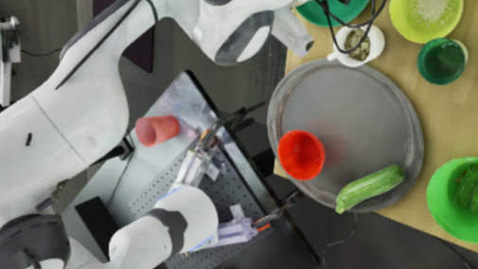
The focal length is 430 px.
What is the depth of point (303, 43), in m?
0.680
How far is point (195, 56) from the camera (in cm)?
206.6
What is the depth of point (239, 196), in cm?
109.4
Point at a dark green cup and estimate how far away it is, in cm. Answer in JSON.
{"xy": [446, 63], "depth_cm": 77.2}
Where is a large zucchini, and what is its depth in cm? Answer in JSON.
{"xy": [391, 176], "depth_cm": 83.9}
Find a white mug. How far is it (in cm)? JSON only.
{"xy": [376, 39], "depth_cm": 77.1}
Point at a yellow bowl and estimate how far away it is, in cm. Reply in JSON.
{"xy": [405, 28], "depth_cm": 76.7}
